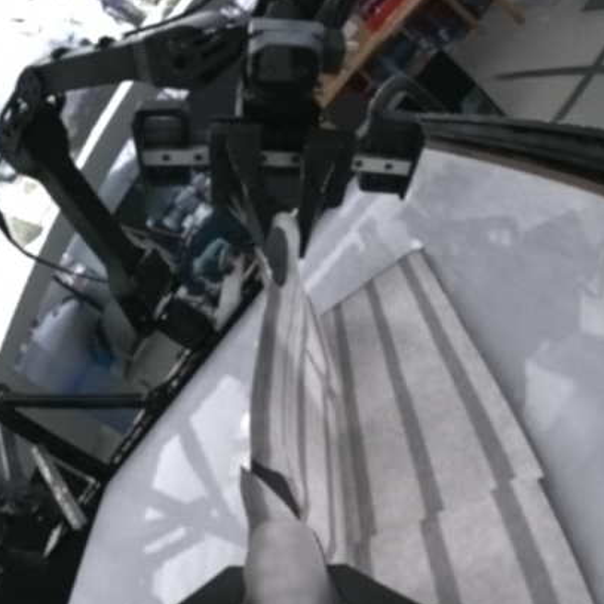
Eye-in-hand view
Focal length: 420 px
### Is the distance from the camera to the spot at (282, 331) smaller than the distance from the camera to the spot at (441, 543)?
no

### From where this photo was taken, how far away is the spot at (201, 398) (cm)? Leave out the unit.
49.2

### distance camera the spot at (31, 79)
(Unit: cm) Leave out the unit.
31.6

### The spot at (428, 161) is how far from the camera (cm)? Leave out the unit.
33.5

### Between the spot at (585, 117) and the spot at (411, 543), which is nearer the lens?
spot at (411, 543)

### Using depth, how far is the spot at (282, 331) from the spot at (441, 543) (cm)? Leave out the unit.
9.8

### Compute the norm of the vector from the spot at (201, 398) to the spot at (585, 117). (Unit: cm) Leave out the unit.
165.8

